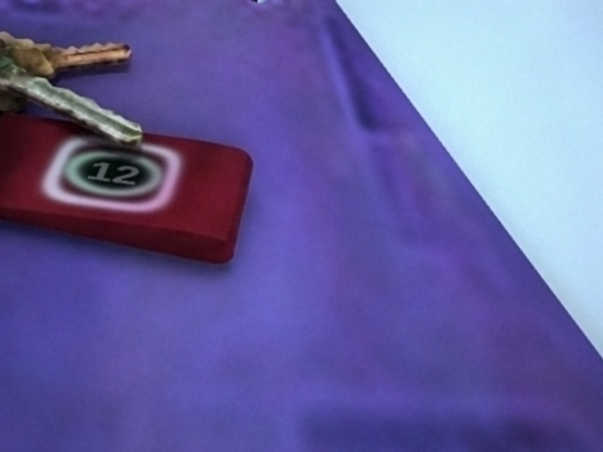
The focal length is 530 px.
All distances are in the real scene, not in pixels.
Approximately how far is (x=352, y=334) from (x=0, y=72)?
0.362 feet

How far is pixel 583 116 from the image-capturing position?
20.2 centimetres

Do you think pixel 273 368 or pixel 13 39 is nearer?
pixel 273 368

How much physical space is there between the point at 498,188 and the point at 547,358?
6.0 cm

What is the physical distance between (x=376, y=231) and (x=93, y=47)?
0.099 meters

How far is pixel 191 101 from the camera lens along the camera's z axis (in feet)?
0.516

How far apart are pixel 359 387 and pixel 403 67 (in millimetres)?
125

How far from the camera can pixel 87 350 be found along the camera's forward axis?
11.3cm

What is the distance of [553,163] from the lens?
18.5 centimetres

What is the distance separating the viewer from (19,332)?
112mm

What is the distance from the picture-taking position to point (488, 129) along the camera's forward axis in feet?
0.618

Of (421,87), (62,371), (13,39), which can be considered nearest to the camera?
(62,371)

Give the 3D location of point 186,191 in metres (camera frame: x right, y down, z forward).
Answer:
(-0.027, -0.008, 0.123)

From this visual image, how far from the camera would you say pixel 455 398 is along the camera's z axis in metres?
0.123

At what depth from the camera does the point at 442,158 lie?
0.535 ft

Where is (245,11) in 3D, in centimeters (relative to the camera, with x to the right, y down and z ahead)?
(-1.9, -7.4, 18.4)

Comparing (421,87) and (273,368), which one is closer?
(273,368)

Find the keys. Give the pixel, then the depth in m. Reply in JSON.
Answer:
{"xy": [84, 158], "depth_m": 0.126}
